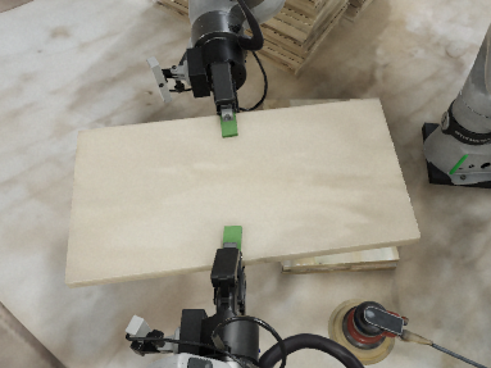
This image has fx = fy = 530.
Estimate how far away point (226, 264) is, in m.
0.607
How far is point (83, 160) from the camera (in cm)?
74.4
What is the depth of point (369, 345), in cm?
101.2
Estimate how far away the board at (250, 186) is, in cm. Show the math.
True size ≈ 45.0 cm
Endpoints: (70, 210), (399, 167)
Size in the image = sqrt((399 - 70)^2 + (210 - 167)^2) = 332 px
Distance from the camera = focal length * true size / size in the image = 530 * 45.0 / 332 = 71.8 cm
